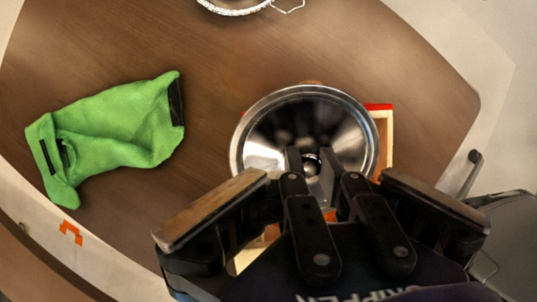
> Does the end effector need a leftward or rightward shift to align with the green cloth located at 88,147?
left
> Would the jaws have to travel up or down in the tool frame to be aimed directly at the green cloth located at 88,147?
down
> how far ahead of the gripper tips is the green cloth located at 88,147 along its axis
10.3 cm
